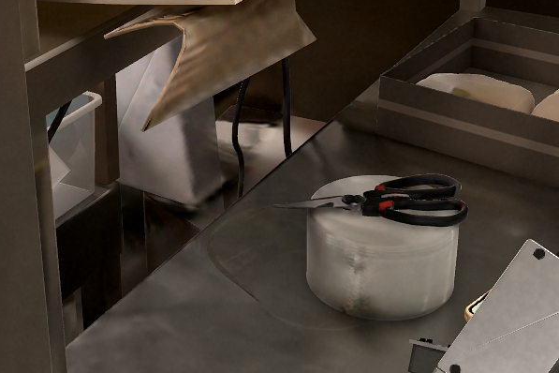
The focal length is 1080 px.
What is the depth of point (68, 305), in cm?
133.9
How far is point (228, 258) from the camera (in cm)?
115.3
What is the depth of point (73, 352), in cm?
100.9
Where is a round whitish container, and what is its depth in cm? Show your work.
Pixel: (375, 239)
Opposite edges: (311, 221), (441, 241)
Span in the image = sqrt((441 - 311)**2 + (241 - 221)**2) = 132 px
Real span ~ 12.6 cm
Distance = focal length * real span / span in the image = 1080 * 12.6 / 132 = 103.1 cm
